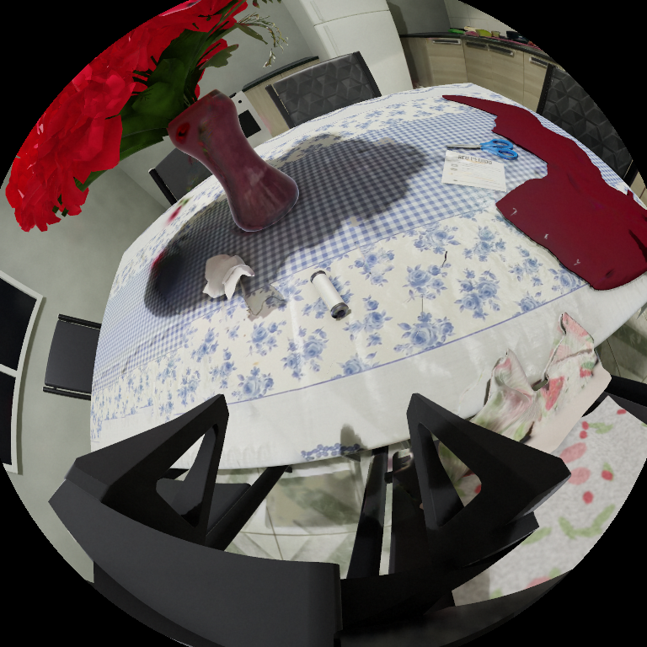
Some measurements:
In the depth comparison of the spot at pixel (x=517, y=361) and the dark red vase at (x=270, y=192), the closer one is the spot at pixel (x=517, y=361).
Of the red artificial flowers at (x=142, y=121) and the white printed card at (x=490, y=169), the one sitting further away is the white printed card.
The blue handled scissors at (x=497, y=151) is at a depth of 0.26 m.
